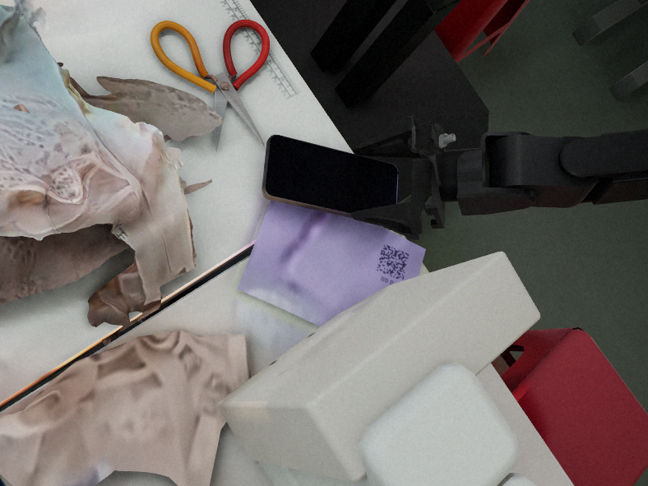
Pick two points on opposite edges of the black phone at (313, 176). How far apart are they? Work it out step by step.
Real span ≈ 16.5 cm
Endpoints: (263, 165), (397, 194)
Apparent span = √((397 − 263)² + (194 − 165)²) = 137 px
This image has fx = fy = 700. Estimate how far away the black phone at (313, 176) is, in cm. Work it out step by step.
Distance = focal length × real span / apparent span = 700 × 16.5 / 137 = 84.3 cm
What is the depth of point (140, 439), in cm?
67.5
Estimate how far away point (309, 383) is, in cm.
56.2
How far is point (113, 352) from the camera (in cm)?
69.9
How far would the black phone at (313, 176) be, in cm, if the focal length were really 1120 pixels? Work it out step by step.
Distance = focal length × real span / apparent span = 1120 × 16.5 / 137 = 134.9 cm
